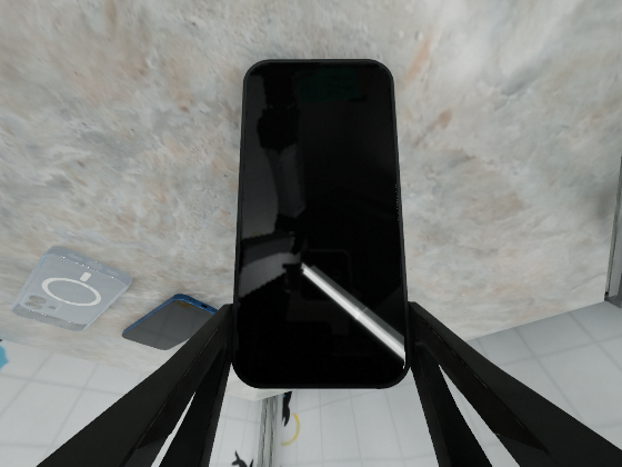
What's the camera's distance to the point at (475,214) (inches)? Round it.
8

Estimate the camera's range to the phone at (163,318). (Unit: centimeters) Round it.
29

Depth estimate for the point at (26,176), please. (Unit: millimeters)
165

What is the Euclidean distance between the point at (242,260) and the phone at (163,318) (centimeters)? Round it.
27

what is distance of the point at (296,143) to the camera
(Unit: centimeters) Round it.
10

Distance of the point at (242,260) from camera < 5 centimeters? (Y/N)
N

